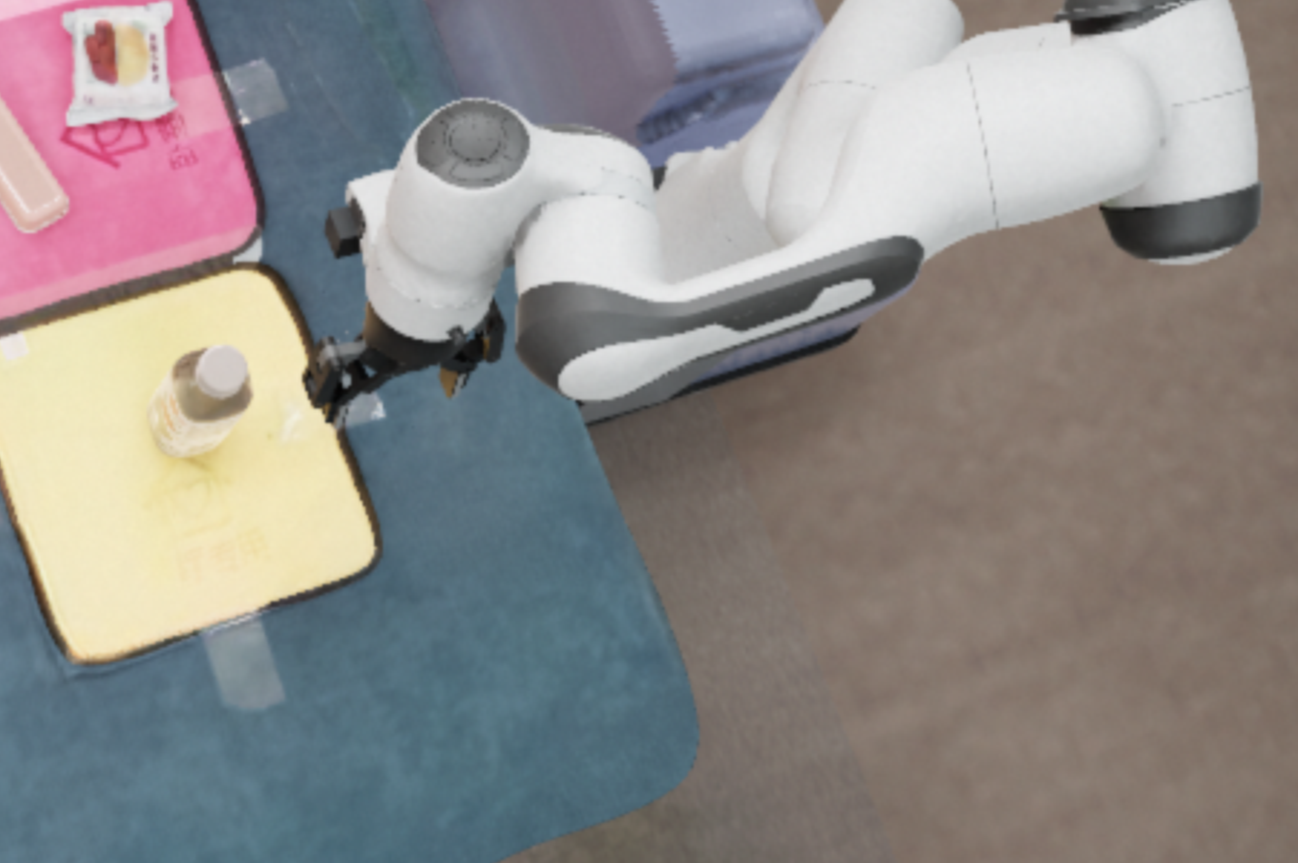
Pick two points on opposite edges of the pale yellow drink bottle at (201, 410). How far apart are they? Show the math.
Physical size ≈ 6.7 cm
Opposite edges: (161, 383), (230, 429)
Size in the image = √((230 - 161)² + (429 - 383)²) = 83 px
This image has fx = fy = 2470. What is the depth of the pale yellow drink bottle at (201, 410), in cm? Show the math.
Depth = focal length × physical size / size in the image = 2470 × 6.7 / 83 = 199.4 cm
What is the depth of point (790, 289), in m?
1.54
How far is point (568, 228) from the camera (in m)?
1.57
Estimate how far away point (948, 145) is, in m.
1.53
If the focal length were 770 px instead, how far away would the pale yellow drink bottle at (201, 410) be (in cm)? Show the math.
Depth = focal length × physical size / size in the image = 770 × 6.7 / 83 = 62.2 cm
